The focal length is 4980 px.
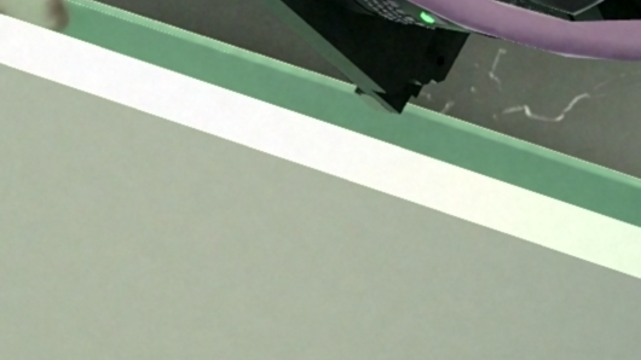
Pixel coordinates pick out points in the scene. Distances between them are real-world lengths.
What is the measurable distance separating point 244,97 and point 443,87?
1.04m

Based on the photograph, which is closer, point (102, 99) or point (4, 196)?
point (102, 99)

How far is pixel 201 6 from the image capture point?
5.067 feet

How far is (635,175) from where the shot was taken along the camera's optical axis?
1516 mm

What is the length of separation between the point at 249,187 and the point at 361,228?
1.2 centimetres

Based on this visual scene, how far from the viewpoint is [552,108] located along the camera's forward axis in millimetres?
1526

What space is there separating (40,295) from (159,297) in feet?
0.07

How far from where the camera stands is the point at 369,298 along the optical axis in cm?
51.5

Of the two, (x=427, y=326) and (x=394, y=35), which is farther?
(x=394, y=35)

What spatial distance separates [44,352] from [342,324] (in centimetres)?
5.8

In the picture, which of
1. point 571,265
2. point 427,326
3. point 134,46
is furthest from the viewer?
point 134,46

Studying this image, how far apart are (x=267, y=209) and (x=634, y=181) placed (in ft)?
3.26

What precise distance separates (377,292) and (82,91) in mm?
41

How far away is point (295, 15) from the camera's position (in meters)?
1.17

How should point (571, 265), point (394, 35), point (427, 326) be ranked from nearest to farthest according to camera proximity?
point (571, 265) < point (427, 326) < point (394, 35)

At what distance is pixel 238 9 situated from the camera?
1.54 meters

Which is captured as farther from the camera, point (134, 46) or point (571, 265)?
point (134, 46)

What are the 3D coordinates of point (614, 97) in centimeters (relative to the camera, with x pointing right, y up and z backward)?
(9.0, 2.5, -152.7)

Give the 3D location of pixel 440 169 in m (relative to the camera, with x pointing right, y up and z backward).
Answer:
(0.012, 0.001, -0.486)

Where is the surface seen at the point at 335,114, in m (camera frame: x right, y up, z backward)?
(0.005, 0.020, -1.516)

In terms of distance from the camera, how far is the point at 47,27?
5.034ft

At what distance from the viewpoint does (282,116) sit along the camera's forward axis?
490 millimetres

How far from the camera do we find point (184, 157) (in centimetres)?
49.8
